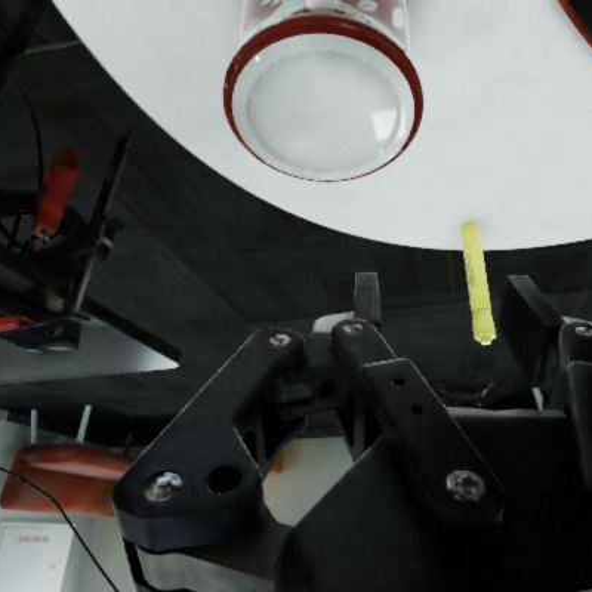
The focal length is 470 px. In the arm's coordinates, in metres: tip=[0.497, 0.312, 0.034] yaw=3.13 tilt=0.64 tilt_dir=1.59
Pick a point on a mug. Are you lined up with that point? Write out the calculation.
Mug: pixel (341, 111)
Where the gripper would land if lowered straight down: (417, 105)
Gap right in the picture ≈ -0.035 m
Gap up in the picture ≈ -0.004 m
Picture right, in the arm's axes = (cos(yaw), sin(yaw)) = (cos(3.13), sin(3.13)) = (-1.000, 0.012)
Picture up, in the arm's axes = (-sin(yaw), cos(yaw)) = (-0.012, -1.000)
Move = gap right * picture right + gap up * picture up = -0.035 * (-1.000, 0.012) + (-0.004) * (-0.012, -1.000) = (0.035, 0.004) m
Target = tip + move = (0.497, 0.312) + (0.035, 0.004) = (0.532, 0.316) m
Distance to move = sqrt(0.035^2 + 0.004^2) = 0.035 m
Lined up (within 0.02 m)? 0.035 >= 0.02, so no
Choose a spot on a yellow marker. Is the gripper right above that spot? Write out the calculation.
Yellow marker: pixel (478, 298)
Where the gripper would land if lowered straight down: (417, 105)
Gap right in the picture ≈ 0.083 m
Gap up in the picture ≈ -0.215 m
Picture right, in the arm's axes = (cos(yaw), sin(yaw)) = (cos(3.13), sin(3.13)) = (-1.000, 0.012)
Picture up, in the arm's axes = (-sin(yaw), cos(yaw)) = (-0.012, -1.000)
Move = gap right * picture right + gap up * picture up = 0.083 * (-1.000, 0.012) + (-0.215) * (-0.012, -1.000) = (-0.080, 0.216) m
Target = tip + move = (0.497, 0.312) + (-0.080, 0.216) = (0.417, 0.528) m
Distance to move = sqrt((-0.080)^2 + 0.216^2) = 0.230 m
Lined up (within 0.02 m)? 0.230 >= 0.02, so no
